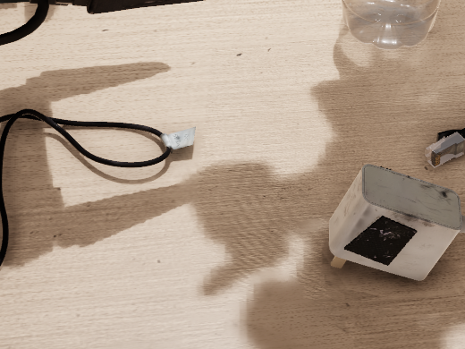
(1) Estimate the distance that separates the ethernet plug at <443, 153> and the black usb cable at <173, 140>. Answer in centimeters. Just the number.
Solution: 15.3
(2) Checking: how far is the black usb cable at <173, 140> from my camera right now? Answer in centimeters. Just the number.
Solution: 67.6
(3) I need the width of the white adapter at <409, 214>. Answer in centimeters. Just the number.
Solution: 5.9
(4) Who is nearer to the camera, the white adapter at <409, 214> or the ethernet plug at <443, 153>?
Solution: white adapter
